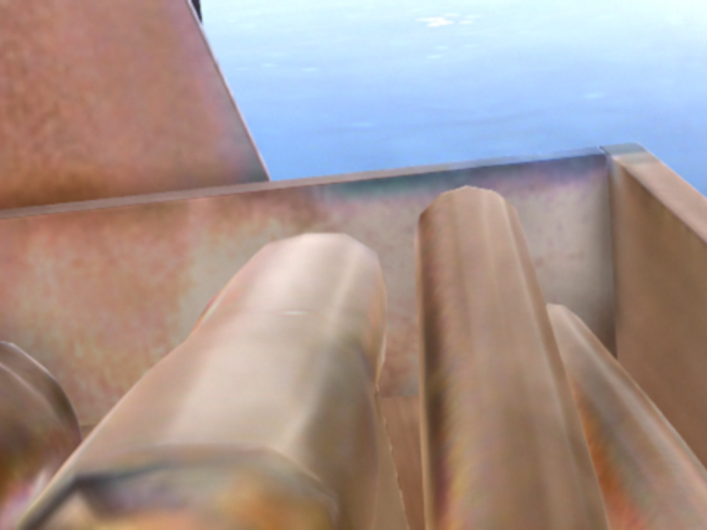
[request] closer one? the brown wooden handle near x=528, y=463 / the spot at pixel x=442, y=8
[reply] The brown wooden handle near x=528, y=463 is closest.
[request] Can you measure the spot at pixel x=102, y=461 to the brown wooden handle near x=528, y=463?
[reply] My estimate is 8.4 centimetres.
[request] What depth does the camera see the spot at pixel x=550, y=223 at?
[reply] I'd say 33.3 centimetres.
